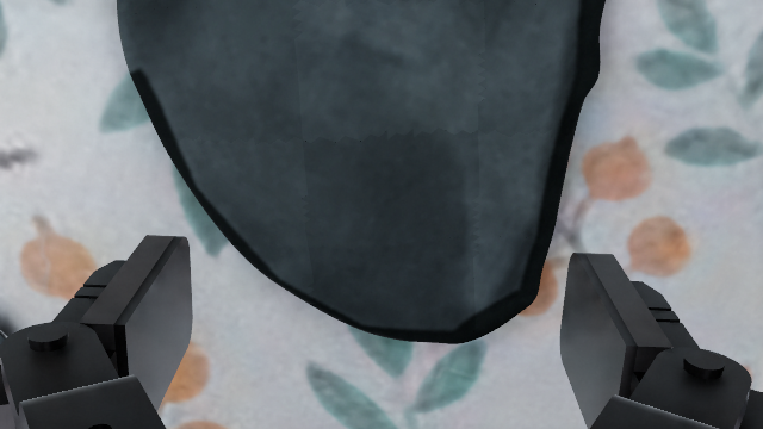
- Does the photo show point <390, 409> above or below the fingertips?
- In the photo, point <390, 409> is below the fingertips.
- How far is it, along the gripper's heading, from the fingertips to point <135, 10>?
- 8.1 centimetres ahead.
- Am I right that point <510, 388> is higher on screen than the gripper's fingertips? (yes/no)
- No.
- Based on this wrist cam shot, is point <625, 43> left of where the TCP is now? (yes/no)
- No
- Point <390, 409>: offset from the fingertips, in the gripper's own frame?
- You'd move 0.2 centimetres right, 9.1 centimetres down and 9.9 centimetres forward.
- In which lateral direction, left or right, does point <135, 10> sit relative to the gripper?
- I'd say left.
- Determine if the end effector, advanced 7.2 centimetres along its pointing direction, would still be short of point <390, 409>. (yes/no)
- Yes
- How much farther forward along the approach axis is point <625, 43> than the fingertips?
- Roughly 9.7 centimetres ahead of the tips.
